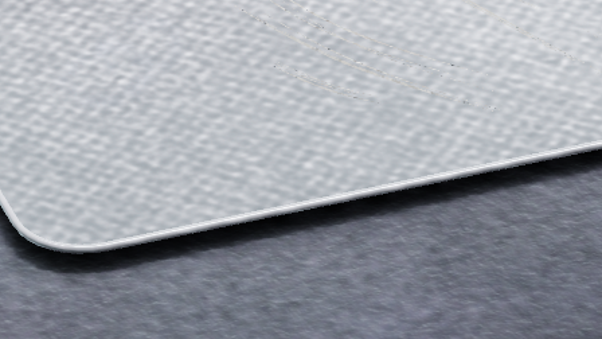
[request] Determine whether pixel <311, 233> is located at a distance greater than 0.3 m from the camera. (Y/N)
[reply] Y.
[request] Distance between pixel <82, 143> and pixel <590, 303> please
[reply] 0.065 m.
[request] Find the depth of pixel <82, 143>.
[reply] 0.527 m.
